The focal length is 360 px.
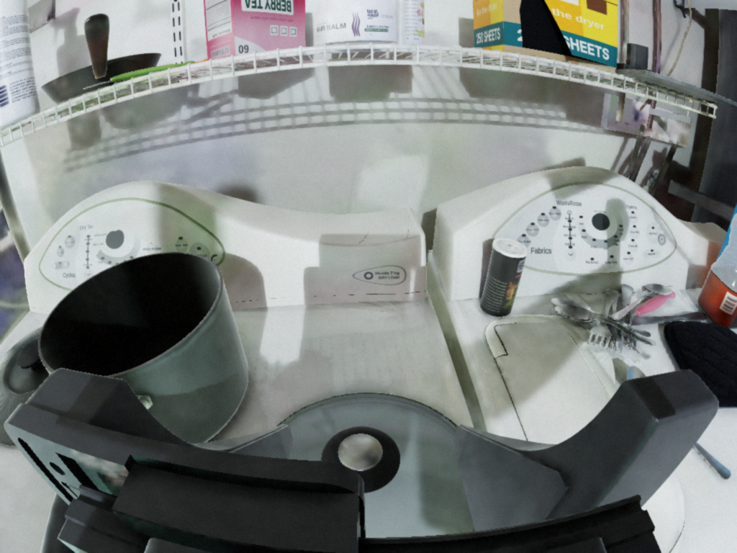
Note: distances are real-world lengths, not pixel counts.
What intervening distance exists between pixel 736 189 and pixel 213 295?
3.521ft

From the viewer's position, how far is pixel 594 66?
0.402 metres

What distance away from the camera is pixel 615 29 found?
14.49 inches

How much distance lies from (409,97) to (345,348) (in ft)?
1.722

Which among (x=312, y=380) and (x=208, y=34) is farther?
(x=208, y=34)

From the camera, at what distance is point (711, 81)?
632 mm

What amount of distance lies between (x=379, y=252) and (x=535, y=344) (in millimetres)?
218

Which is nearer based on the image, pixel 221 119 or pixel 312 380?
pixel 312 380

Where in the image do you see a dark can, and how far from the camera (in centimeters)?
(511,260), 37.8 centimeters

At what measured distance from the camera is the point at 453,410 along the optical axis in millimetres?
315

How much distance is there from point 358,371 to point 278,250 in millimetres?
185

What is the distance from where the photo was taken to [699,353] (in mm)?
318

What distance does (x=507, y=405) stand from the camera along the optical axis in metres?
0.311

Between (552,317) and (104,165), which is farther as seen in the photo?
(104,165)

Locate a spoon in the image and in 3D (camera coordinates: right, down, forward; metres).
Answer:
(661, 289), at (0.466, 0.020, 0.448)

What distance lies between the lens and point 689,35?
0.567m

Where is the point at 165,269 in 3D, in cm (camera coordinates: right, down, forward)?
(-22.1, -0.7, 35.4)

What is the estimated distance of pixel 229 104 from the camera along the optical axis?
2.067 feet

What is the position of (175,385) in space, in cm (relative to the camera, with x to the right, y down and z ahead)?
(-14.0, 7.9, 23.0)
